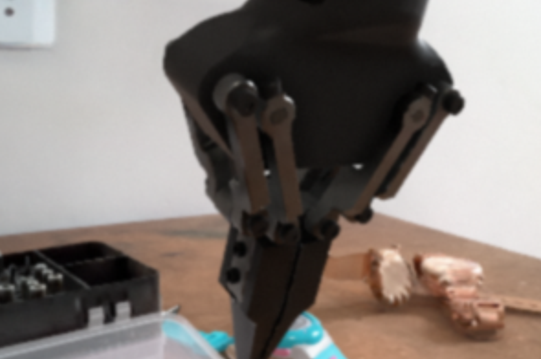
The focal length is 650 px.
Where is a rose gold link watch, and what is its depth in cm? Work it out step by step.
Position in the image: (428, 270)
Endpoints: (443, 305), (482, 270)
Apparent span = sqrt((482 - 443)**2 + (305 - 270)**2) = 52 px
Physical span ~ 3.5 cm
Depth = focal length * physical span / apparent span = 650 * 3.5 / 52 = 43.8 cm
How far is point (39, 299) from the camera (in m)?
0.294
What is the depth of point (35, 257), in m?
0.374
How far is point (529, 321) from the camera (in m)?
0.397
